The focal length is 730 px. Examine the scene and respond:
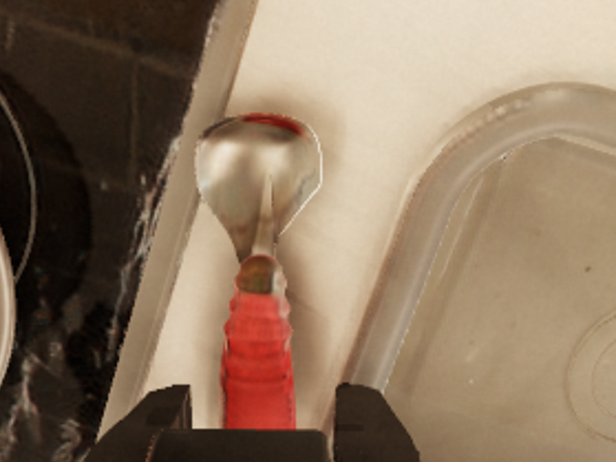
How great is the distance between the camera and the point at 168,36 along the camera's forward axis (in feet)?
0.564

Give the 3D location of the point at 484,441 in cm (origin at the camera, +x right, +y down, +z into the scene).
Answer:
(6.8, 8.1, 28.0)

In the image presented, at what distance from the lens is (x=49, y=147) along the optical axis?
179 millimetres

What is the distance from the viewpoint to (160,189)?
0.182 meters

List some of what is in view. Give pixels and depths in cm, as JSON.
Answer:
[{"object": "spoon", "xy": [257, 166], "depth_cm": 18.3}]

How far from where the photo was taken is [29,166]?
0.591ft

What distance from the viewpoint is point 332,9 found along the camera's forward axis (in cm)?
17.5

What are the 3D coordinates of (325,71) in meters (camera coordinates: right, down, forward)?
(0.004, -0.039, 0.179)

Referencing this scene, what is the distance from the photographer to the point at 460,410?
0.276m

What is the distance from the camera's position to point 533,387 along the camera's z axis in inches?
10.79

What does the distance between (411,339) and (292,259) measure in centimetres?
9.3

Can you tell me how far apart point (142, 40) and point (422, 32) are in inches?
2.64

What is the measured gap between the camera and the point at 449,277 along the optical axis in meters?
0.261

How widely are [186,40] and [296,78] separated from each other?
0.028 meters
